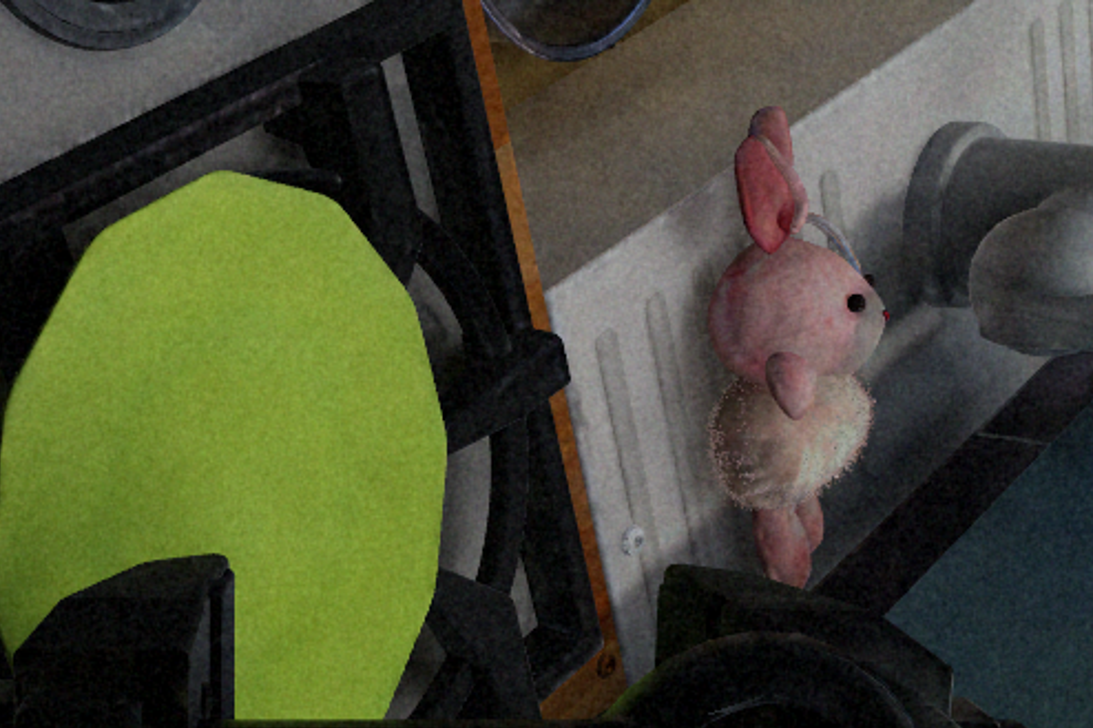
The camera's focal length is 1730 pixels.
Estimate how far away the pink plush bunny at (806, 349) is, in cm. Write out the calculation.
Real size ≈ 3.5 cm
Endpoints: (710, 337), (869, 357)
Size in pixels = sqrt((869 - 710)^2 + (357 - 337)^2) = 160 px
Distance = focal length * real size / size in pixels = 1730 * 3.5 / 160 = 37.8 cm
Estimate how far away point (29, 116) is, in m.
0.25
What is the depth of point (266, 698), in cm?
26.2
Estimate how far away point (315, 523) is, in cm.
27.0
